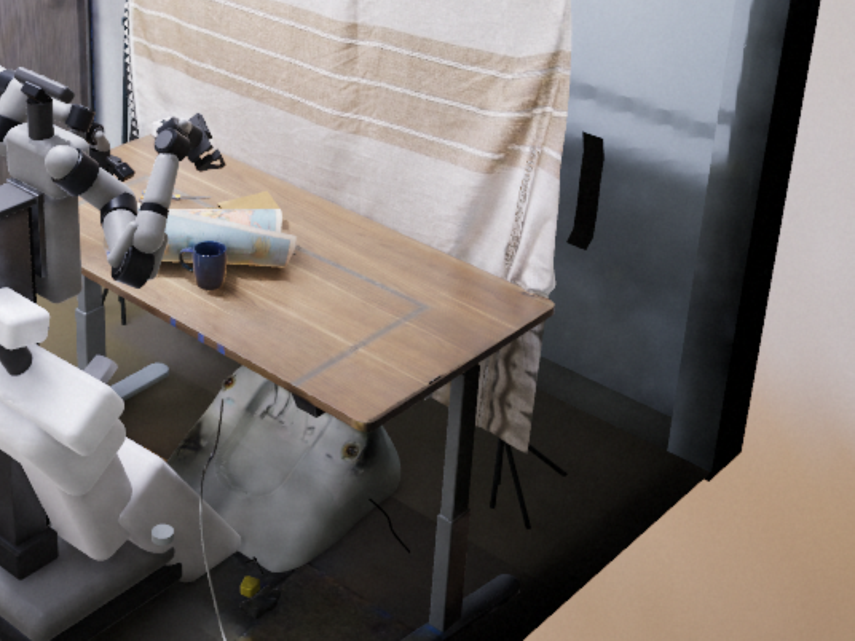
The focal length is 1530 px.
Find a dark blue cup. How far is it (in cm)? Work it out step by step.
Location: (211, 259)
Edge pixels: (202, 242), (202, 288)
Size in pixels = 288 - 242 = 46 px
Real size ≈ 11.8 cm
Distance from the camera = focal length · real size / size in pixels = 1530 · 11.8 / 46 = 392.5 cm
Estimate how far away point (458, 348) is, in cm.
364.9
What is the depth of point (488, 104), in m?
3.83
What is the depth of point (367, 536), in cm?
433.7
